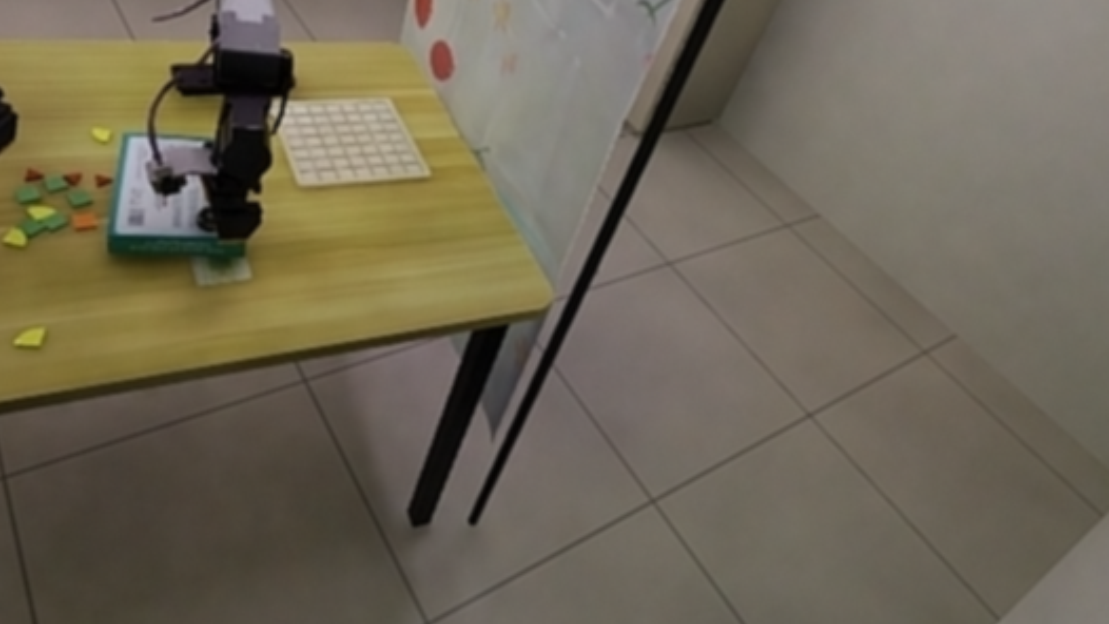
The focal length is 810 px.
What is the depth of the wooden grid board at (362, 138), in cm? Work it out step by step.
Actual span ≈ 22.3 cm
Endpoints: (282, 145), (411, 135)
Apparent span = √((411 - 282)² + (145 - 135)²) = 129 px
Distance from the camera = focal length × actual span / apparent span = 810 × 22.3 / 129 = 140.0 cm
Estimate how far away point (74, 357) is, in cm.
93.9
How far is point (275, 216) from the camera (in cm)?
119.7
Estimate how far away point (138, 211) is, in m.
1.08
